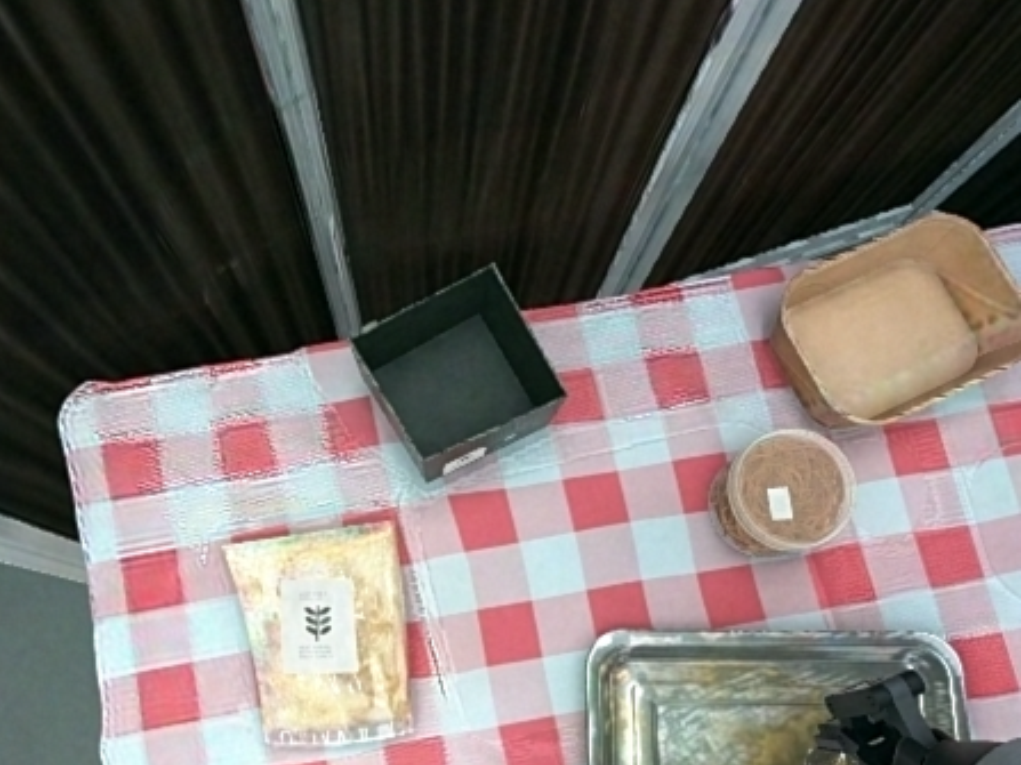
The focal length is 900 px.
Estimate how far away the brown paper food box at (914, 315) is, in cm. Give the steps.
Actual size ≈ 16.9 cm
Opposite edges: (786, 375), (1009, 271)
Apparent size = √((1009 − 786)² + (375 − 271)²) = 246 px
Distance = focal length × actual size ÷ apparent size = 900 × 16.9 ÷ 246 = 61.8 cm
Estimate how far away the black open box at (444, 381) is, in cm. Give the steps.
Actual size ≈ 11.5 cm
Opposite edges: (384, 412), (536, 335)
Apparent size = √((536 − 384)² + (412 − 335)²) = 170 px
Distance = focal length × actual size ÷ apparent size = 900 × 11.5 ÷ 170 = 60.9 cm
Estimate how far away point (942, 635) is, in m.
0.638
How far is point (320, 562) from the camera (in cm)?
62.7
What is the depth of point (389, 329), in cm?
61.3
